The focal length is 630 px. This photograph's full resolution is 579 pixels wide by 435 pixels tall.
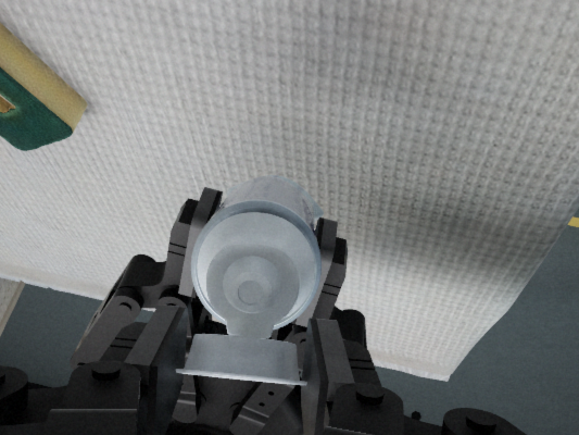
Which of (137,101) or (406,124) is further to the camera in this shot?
(137,101)

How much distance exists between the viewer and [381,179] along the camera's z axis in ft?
1.493

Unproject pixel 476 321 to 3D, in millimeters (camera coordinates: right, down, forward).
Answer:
(183, 101, 625)

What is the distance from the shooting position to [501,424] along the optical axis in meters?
0.108

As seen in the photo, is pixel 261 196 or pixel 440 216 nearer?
pixel 261 196

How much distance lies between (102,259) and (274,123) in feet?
1.272

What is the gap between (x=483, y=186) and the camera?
1.411 ft

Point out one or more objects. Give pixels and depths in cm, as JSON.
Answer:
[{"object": "toothpaste tube", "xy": [278, 274], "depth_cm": 16.0}]

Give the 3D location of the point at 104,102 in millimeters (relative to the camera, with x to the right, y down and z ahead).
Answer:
(-136, -84, 459)

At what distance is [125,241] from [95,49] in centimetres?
30.3

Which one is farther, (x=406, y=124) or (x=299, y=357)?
(x=406, y=124)

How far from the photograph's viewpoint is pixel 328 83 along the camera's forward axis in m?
0.383

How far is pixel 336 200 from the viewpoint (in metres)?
0.495

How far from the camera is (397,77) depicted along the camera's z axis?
36.5 centimetres

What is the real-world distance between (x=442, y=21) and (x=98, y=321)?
0.221m

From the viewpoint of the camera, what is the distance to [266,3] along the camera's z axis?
1.123 ft

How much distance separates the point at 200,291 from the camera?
0.178 m

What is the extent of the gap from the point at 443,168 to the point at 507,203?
0.181ft
